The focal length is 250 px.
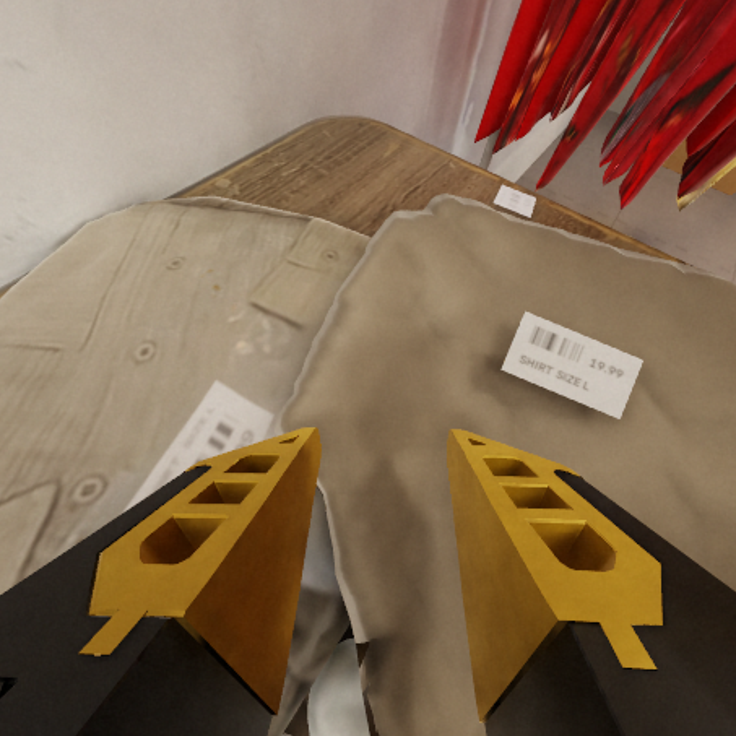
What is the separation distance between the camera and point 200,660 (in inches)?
1.57

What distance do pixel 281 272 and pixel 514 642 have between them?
204mm

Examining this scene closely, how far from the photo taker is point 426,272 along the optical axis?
0.176 meters

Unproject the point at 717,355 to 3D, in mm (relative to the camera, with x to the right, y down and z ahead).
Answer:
(236, -11, 145)

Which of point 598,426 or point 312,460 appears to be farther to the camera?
point 598,426

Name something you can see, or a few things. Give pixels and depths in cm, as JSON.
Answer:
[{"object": "white paper label", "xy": [517, 203], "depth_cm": 23.1}]

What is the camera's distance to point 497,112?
35.2cm

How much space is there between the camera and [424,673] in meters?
0.104

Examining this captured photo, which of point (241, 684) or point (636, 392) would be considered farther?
point (636, 392)

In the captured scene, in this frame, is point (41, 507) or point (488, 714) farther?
point (41, 507)

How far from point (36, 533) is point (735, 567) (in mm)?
320

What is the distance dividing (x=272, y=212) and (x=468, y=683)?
317 mm

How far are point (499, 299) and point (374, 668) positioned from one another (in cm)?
20.0

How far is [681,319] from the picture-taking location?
0.155m

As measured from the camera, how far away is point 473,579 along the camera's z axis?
2.45 inches

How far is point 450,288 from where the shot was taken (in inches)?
6.61

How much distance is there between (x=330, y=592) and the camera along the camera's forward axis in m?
0.126

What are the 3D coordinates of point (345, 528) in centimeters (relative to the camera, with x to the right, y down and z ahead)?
(-0.8, 7.3, 12.2)
